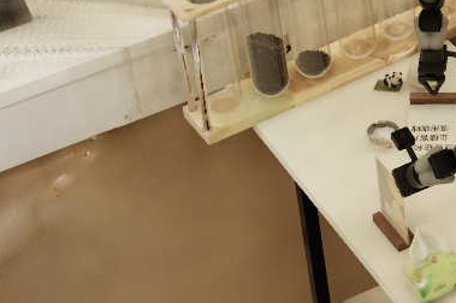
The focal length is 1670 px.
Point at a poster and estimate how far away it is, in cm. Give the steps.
Pixel: (390, 206)
Edges: (374, 156), (399, 251)
Apparent size = √((399 − 374)² + (251 − 156)²) = 98 px
Physical size ≈ 23.1 cm
Depth = focal length × physical size / apparent size = 1670 × 23.1 / 98 = 393.6 cm
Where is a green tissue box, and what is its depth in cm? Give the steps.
Pixel: (434, 268)
Edges: (416, 230), (443, 295)
Apparent size = √((443 − 416)² + (295 − 230)²) = 70 px
Physical size ≈ 15.9 cm
Depth = focal length × physical size / apparent size = 1670 × 15.9 / 70 = 379.3 cm
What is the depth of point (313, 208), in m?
4.457
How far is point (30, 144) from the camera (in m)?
4.271
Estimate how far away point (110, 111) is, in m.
4.336
